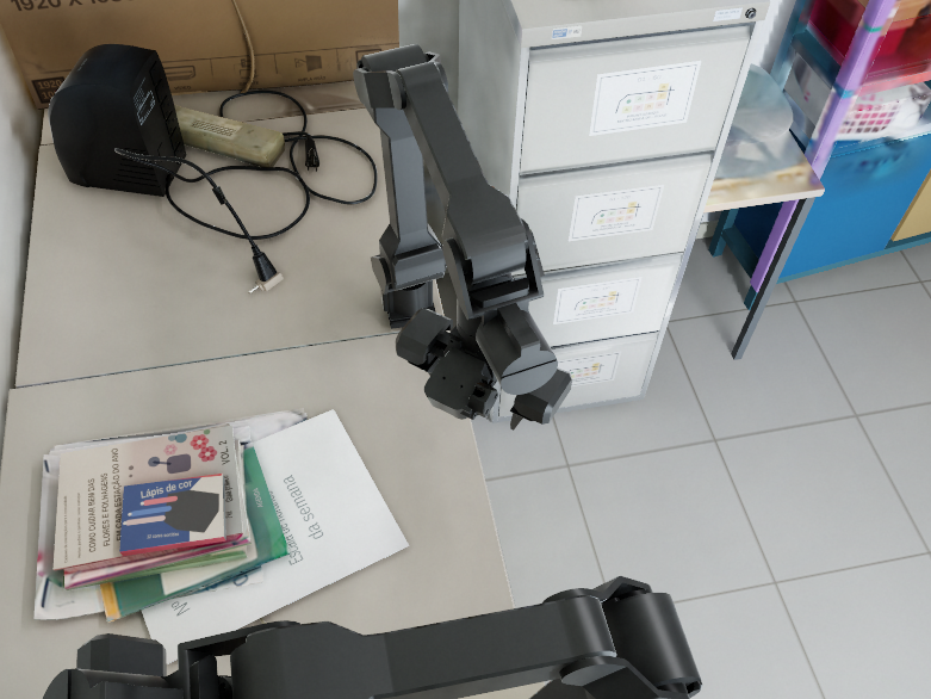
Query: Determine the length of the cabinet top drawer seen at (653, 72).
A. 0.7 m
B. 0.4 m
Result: B
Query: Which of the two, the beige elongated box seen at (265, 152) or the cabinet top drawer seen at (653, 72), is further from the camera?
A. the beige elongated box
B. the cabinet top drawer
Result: B
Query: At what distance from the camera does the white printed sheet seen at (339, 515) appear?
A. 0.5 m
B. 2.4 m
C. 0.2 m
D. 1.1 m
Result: D
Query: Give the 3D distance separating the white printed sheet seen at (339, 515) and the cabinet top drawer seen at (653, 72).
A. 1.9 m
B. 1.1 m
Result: B
